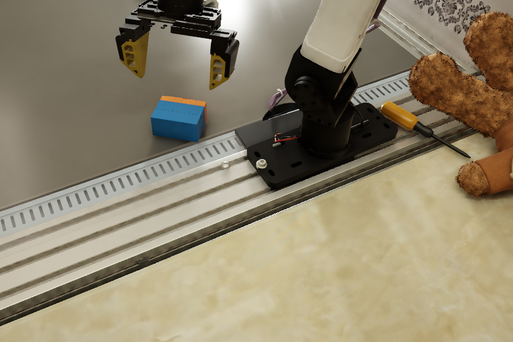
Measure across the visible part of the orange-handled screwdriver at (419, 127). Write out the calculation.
Real size: about 13.1 cm
Endpoints: (382, 105), (470, 158)
Apparent size = sqrt((470 - 382)^2 + (158 - 105)^2) = 103 px
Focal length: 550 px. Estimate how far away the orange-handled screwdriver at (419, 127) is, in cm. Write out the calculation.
Distance from the camera = focal length * real size / apparent size = 550 * 13.1 / 103 = 70.0 cm
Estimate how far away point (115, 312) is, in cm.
55.0
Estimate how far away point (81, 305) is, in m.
0.556
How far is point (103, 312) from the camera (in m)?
0.550
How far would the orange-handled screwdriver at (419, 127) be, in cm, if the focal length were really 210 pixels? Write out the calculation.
Distance from the camera = focal length * real size / apparent size = 210 * 13.1 / 103 = 26.7 cm
